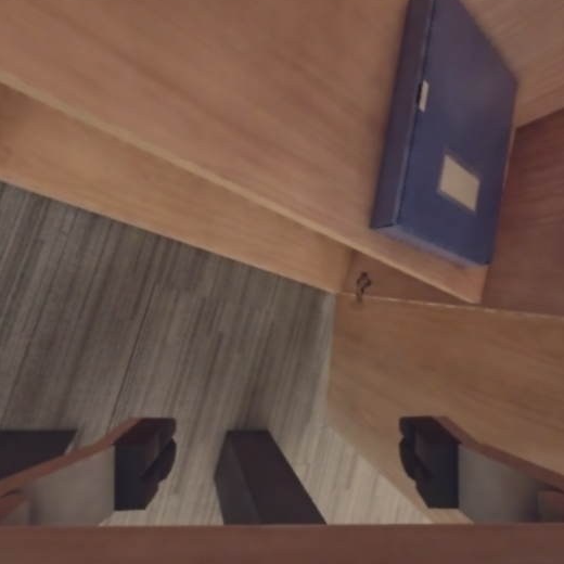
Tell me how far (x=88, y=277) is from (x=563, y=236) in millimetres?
924

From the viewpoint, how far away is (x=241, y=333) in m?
0.74

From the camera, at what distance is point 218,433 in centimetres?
71.5

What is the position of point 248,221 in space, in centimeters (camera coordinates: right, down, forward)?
(-8.5, -16.2, 66.1)

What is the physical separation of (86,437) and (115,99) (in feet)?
2.39

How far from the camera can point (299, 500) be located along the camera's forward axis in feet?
1.71

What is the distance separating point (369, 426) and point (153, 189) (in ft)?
2.66

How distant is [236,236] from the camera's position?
64.9 centimetres

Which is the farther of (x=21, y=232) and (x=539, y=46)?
(x=21, y=232)

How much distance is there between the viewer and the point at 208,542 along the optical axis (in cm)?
3.1

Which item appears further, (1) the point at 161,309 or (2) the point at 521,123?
(1) the point at 161,309

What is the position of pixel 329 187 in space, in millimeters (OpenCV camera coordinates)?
(58, -111, 282)

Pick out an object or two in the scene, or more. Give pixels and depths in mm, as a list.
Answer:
- blue folder (460, 180): 323 mm

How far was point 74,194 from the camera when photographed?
51.2cm

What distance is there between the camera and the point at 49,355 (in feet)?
1.83

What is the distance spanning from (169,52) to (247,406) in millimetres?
797

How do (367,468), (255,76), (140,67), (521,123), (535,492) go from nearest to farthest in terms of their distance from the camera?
1. (535,492)
2. (140,67)
3. (255,76)
4. (521,123)
5. (367,468)

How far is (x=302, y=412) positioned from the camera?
2.733 feet
